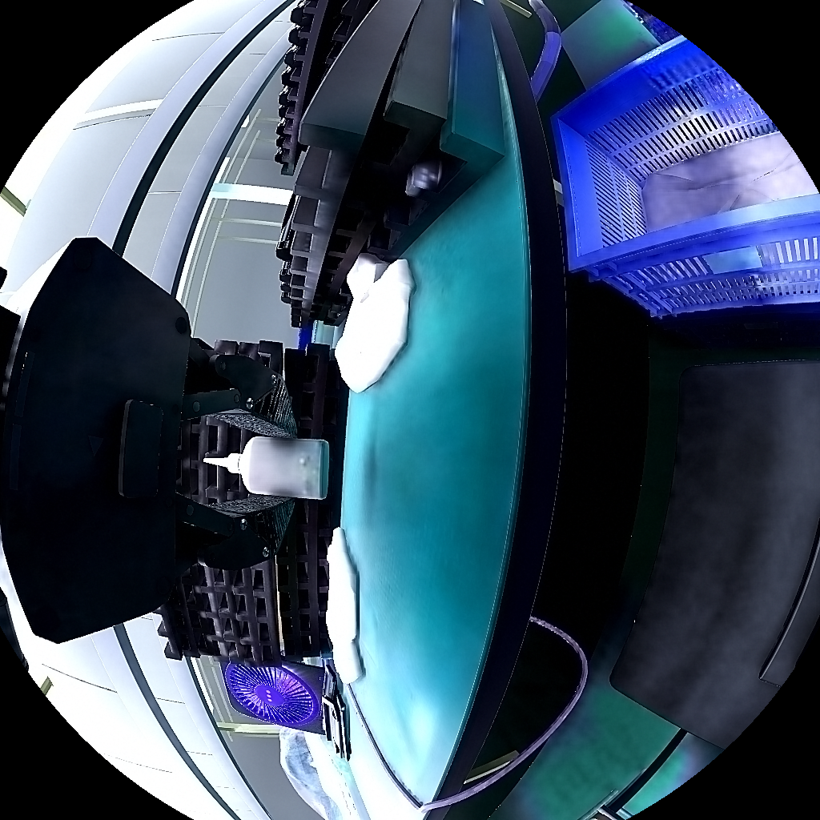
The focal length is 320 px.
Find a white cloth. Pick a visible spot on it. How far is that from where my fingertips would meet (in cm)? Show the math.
Where the fingertips would meet: pixel (289, 467), depth ≈ 19.2 cm
White cloth: pixel (360, 349), depth ≈ 18.9 cm
Ahead = object depth - fingertip depth = 18.9 - 19.2 = -0.3 cm
Right of the fingertips ≈ 4.7 cm
Down from the fingertips ≈ -7.3 cm
Total distance = √(ahead² + right² + down²) = √((-0.3)² + 4.7² + (-7.3)²) = 8.7 cm
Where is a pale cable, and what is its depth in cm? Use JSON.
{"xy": [529, 749], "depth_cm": 9.3}
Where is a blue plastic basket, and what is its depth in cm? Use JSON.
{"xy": [701, 220], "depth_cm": 16.6}
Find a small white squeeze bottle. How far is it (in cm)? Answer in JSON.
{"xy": [267, 462], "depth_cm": 17.5}
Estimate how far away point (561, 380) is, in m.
0.093
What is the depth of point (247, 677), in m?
0.291
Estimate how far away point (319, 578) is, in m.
0.289
